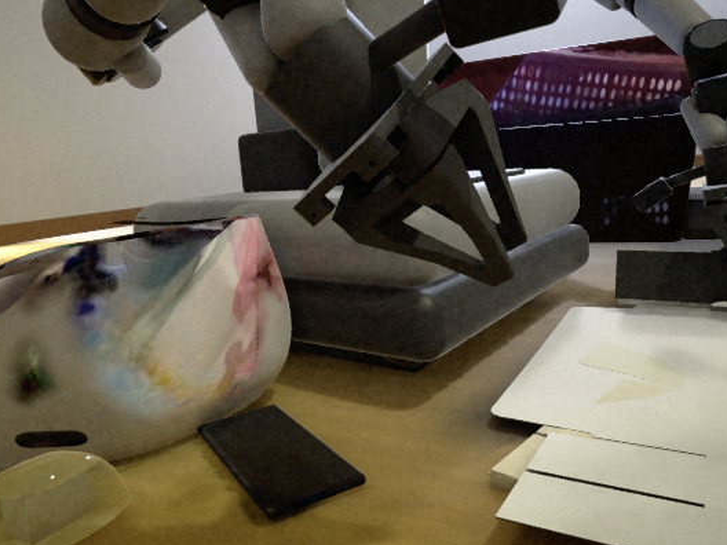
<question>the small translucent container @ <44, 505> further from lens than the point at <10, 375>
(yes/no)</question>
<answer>No.</answer>
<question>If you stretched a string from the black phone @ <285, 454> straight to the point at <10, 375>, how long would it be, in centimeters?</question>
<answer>21.9 centimeters.</answer>
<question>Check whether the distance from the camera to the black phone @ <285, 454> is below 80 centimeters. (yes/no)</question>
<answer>Yes.</answer>
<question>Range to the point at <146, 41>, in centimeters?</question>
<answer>50.7 centimeters.</answer>
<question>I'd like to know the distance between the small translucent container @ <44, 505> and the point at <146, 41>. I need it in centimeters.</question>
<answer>37.2 centimeters.</answer>
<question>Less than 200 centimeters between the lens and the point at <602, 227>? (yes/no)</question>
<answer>Yes.</answer>
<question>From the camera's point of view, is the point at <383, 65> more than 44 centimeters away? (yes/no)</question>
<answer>No.</answer>
